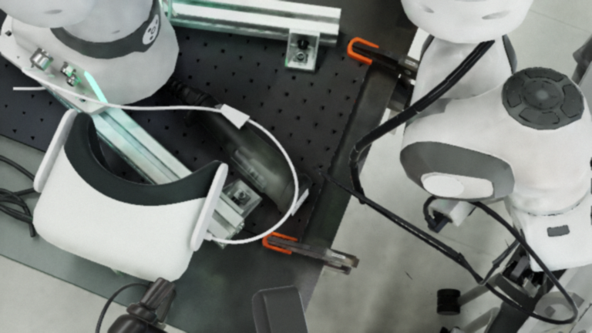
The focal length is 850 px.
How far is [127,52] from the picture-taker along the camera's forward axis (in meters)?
0.949

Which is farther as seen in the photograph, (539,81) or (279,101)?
(279,101)

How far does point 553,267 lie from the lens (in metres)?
0.827

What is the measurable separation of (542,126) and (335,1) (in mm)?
498

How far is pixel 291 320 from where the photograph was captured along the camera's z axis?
0.663 meters

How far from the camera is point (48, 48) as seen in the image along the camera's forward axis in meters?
0.987

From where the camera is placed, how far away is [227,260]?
1051 millimetres

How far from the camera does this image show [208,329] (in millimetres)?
1025

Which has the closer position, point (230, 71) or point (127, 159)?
point (127, 159)

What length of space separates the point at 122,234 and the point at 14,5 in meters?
0.289

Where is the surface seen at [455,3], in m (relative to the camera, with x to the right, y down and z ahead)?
(0.112, -0.115, 0.596)

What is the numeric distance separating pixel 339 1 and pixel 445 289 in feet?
2.632

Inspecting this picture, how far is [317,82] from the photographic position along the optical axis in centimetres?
111.4

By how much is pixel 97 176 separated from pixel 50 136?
0.646ft

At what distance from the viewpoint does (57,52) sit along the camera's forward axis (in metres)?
0.980

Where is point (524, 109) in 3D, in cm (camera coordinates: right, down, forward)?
(20.0, -4.9, 73.9)

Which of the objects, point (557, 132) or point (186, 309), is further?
point (186, 309)
